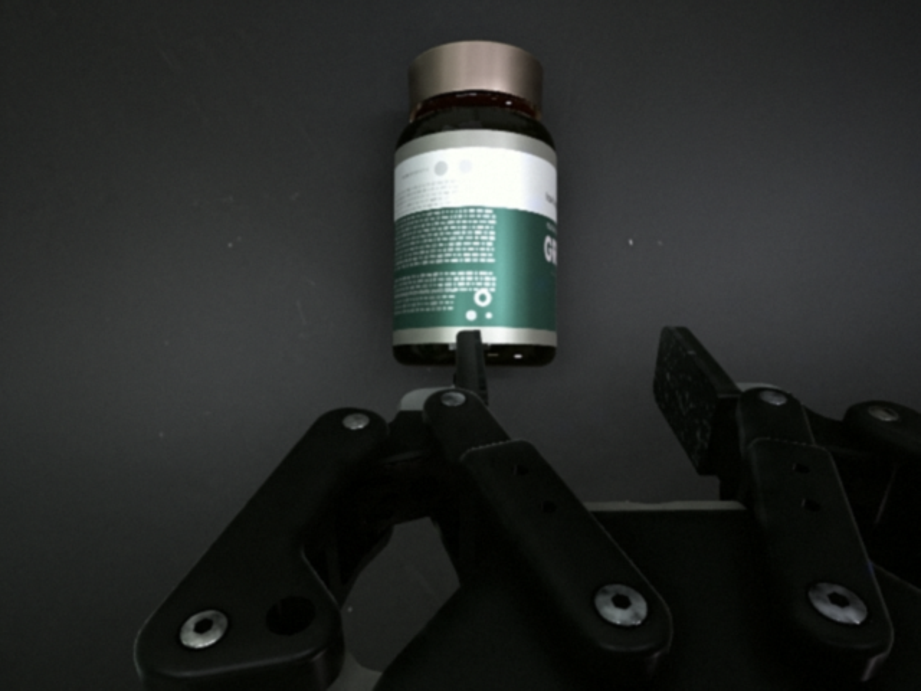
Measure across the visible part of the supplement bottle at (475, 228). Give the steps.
Actual size ≈ 6.0 cm
Endpoints: (394, 228), (556, 228)
Apparent size = 556 - 394 = 162 px
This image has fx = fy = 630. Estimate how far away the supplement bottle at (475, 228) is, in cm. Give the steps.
Distance from the camera = focal length × actual size / apparent size = 630 × 6.0 / 162 = 23.3 cm
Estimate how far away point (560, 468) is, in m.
0.276
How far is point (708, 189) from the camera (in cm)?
28.4
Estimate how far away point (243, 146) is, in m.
0.279
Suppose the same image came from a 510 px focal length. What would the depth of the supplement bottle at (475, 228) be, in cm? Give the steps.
Distance from the camera = focal length × actual size / apparent size = 510 × 6.0 / 162 = 18.9 cm
